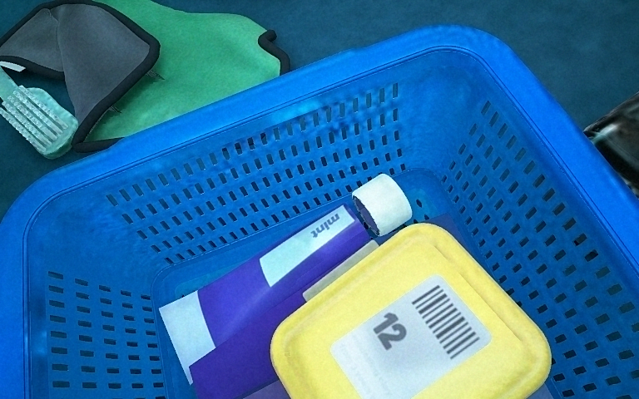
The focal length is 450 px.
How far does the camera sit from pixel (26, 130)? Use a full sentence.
Pixel (26, 130) has a depth from the camera of 35.6cm.
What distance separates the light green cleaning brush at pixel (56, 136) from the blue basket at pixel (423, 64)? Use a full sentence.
The real-world distance between the light green cleaning brush at pixel (56, 136) and the blue basket at pixel (423, 64) is approximately 29.2cm.
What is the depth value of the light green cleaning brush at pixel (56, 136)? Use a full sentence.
Looking through the camera, the light green cleaning brush at pixel (56, 136) is about 35.5cm away.
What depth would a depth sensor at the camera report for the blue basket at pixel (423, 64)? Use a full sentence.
The blue basket at pixel (423, 64) lies at roughly 23.1cm from the camera.
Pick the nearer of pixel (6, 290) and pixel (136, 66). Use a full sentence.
Of pixel (6, 290) and pixel (136, 66), the camera is closer to pixel (6, 290).
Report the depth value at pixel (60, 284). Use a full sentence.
From the lens, pixel (60, 284) is about 21.8cm away.
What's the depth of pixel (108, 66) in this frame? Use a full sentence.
The camera is separated from pixel (108, 66) by 36.9cm.
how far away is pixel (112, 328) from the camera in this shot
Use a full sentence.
Pixel (112, 328) sits 28.6cm from the camera.
